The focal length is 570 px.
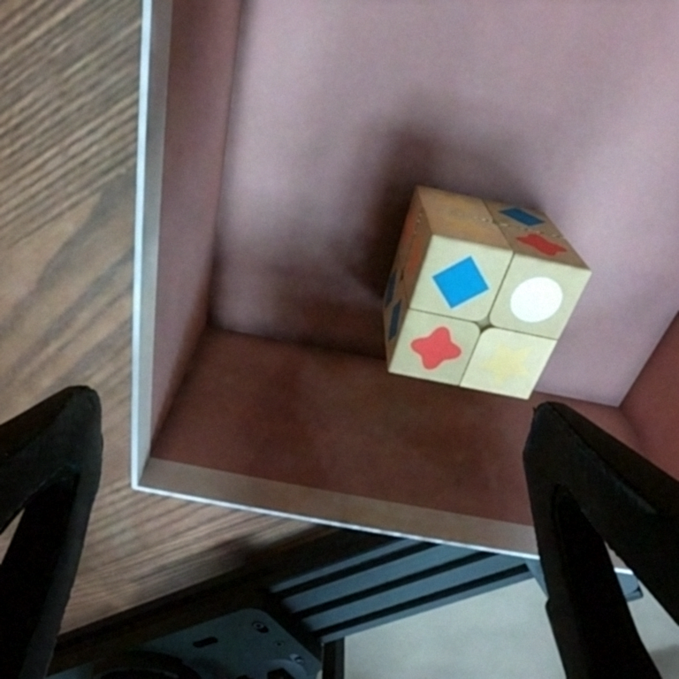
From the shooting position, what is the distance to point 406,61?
0.183 meters

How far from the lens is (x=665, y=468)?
219mm

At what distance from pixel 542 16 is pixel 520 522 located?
15.9cm

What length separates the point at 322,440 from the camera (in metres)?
0.196

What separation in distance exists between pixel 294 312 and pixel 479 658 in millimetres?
1858

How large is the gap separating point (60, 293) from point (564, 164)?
0.659 ft

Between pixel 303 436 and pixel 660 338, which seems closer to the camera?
pixel 303 436

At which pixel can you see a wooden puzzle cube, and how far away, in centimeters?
[477, 259], 16.6 centimeters

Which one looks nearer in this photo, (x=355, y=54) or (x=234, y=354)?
(x=355, y=54)

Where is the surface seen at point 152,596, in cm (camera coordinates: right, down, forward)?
(-11.2, 15.4, 34.2)

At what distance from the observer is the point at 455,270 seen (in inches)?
6.59

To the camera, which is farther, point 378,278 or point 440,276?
point 378,278

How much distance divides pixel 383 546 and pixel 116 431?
0.466ft

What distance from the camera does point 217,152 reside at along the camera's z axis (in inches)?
7.33

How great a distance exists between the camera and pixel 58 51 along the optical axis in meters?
0.186

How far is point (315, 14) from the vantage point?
0.580ft

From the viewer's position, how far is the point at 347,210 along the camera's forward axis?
8.27 inches

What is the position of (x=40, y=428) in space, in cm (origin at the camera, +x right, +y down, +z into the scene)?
(-4.0, 1.2, 7.7)
